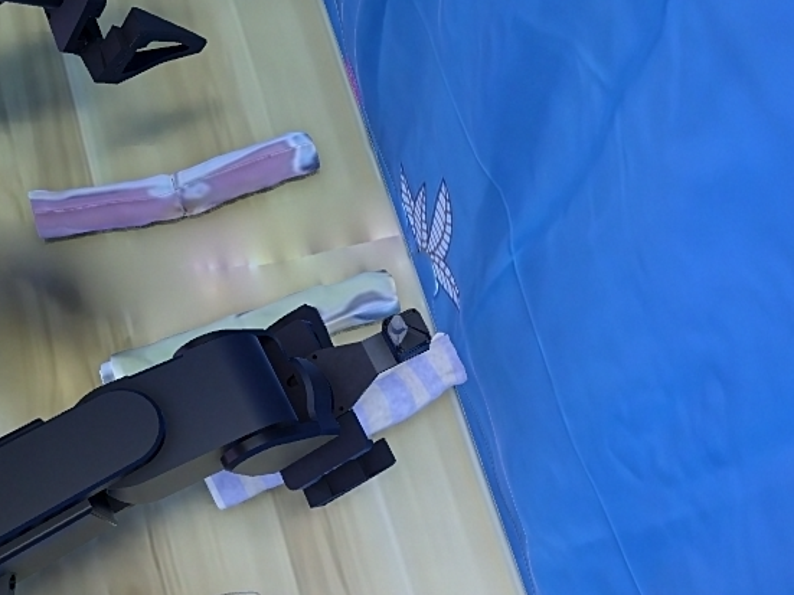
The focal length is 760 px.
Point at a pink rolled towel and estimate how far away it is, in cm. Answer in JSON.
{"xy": [117, 205], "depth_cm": 68.5}
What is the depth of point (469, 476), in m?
0.695
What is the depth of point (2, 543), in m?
0.361
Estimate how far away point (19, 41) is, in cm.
75.1
